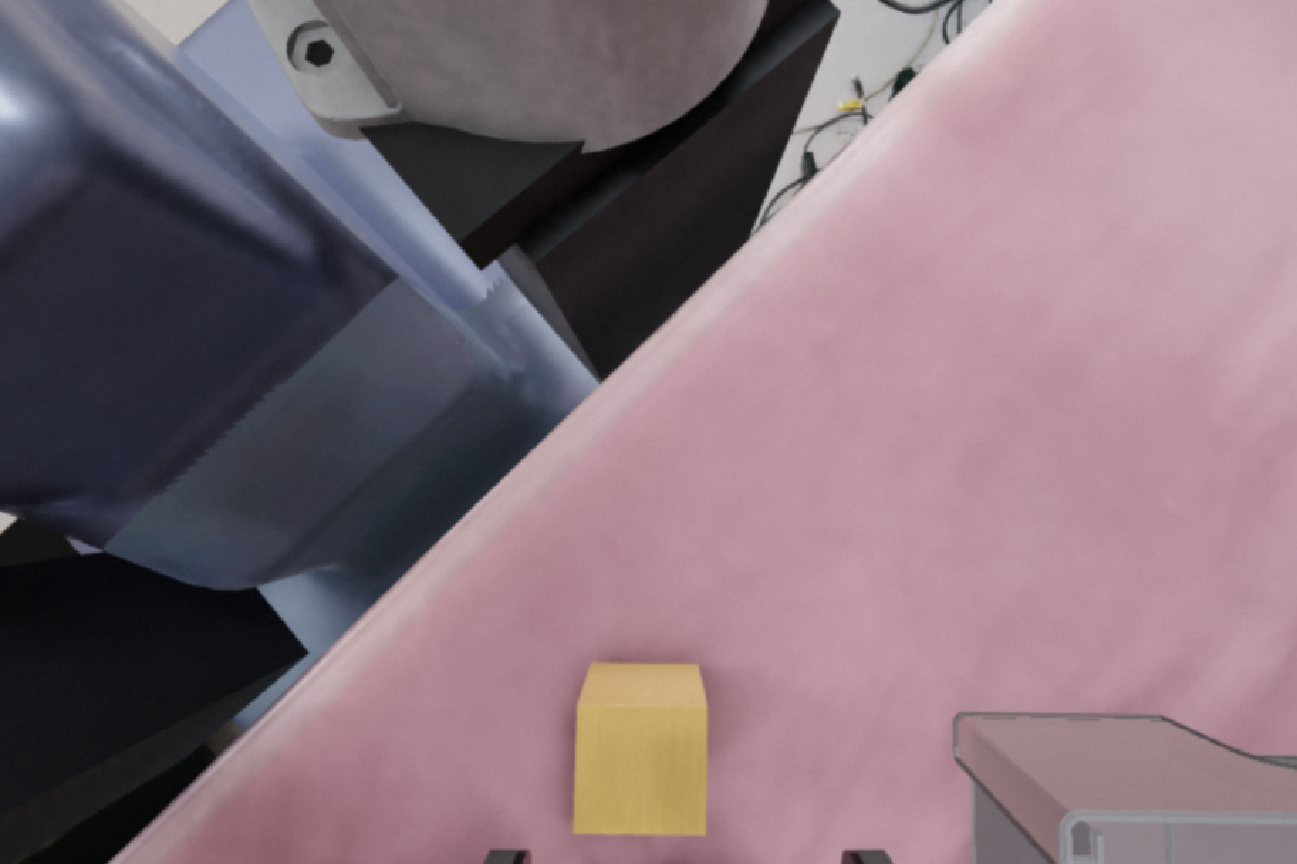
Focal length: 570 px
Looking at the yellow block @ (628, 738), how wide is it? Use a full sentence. The yellow block @ (628, 738) has a width of 3.4 centimeters.
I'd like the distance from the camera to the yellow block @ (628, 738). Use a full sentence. The z-distance from the camera to the yellow block @ (628, 738) is 14.9 centimeters.
